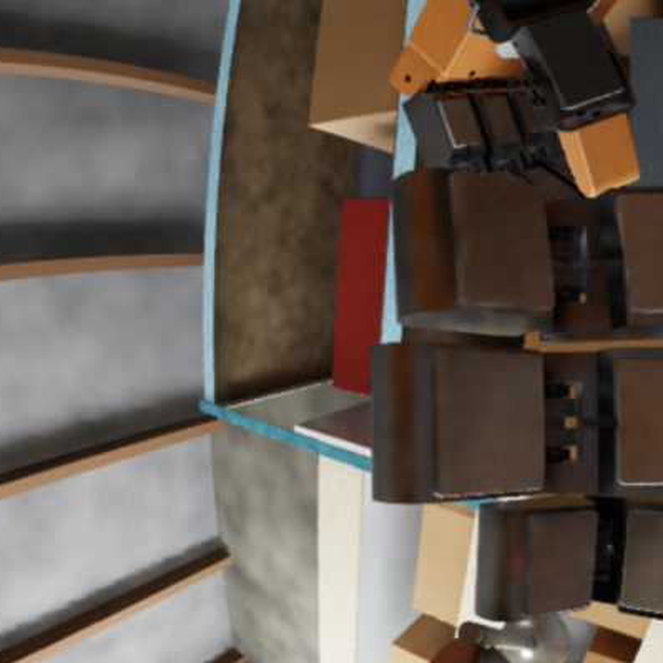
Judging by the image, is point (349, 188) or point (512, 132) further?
point (349, 188)

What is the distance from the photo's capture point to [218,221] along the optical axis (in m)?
1.088

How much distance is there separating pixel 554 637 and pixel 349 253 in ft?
2.593

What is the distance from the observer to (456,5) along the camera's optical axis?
0.721ft

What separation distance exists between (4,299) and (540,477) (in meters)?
1.796

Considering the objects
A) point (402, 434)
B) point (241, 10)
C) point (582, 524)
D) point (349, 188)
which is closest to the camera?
point (402, 434)

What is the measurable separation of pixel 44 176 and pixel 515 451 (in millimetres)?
1849

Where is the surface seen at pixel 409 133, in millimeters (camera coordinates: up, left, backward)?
(304, -109, -725)

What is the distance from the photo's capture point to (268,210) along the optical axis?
3.909ft

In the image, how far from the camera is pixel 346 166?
4.514 ft

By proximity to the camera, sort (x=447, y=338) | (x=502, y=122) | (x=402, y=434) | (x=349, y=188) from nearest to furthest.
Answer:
(x=402, y=434) < (x=502, y=122) < (x=447, y=338) < (x=349, y=188)

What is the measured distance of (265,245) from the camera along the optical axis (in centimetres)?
120.0

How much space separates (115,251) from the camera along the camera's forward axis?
177.1cm

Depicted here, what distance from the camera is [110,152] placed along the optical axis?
1.684 m

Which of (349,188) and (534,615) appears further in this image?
(349,188)

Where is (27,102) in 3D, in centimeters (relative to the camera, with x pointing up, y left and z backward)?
(81.6, 104.0, -140.2)

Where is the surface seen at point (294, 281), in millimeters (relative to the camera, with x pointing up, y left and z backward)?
(129, 94, -1294)

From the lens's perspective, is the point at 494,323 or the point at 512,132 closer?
the point at 494,323

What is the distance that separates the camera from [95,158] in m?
1.645

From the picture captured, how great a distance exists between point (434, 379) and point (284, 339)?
121.6 cm

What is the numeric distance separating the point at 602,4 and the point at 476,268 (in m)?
0.282

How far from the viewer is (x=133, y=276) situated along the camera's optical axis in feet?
6.052

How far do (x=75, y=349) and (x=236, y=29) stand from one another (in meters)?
1.217
